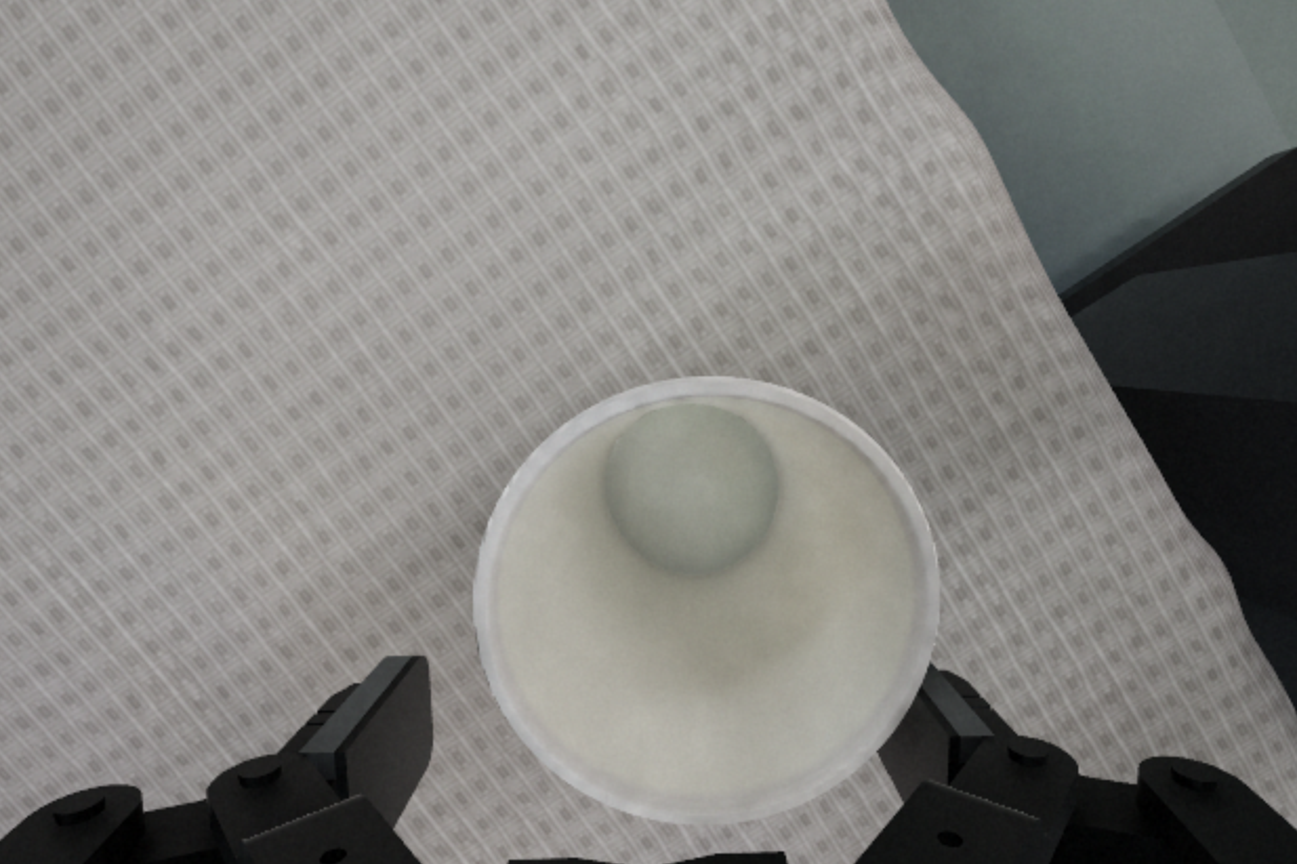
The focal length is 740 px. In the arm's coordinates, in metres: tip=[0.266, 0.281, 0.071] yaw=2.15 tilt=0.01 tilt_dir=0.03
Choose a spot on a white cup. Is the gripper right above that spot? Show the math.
White cup: at (724, 629)
Spot straight below the gripper: (655, 605)
Error right in the picture ~ 0.017 m
Error up in the picture ~ -0.002 m
Picture right, in the arm's axes = (cos(yaw), sin(yaw)) = (cos(2.15), sin(2.15)) = (-0.547, 0.837)
Picture up, in the arm's axes = (-sin(yaw), cos(yaw)) = (-0.837, -0.547)
Move = error right * picture right + error up * picture up = 0.017 * (-0.547, 0.837) + (-0.002) * (-0.837, -0.547) = (-0.008, 0.015) m
Goal = tip + move = (0.266, 0.281) + (-0.008, 0.015) = (0.258, 0.296) m
Length of the move = sqrt((-0.008)**2 + 0.015**2) = 0.017 m
Lined up (within 0.02 m)? 0.017 < 0.02, so yes
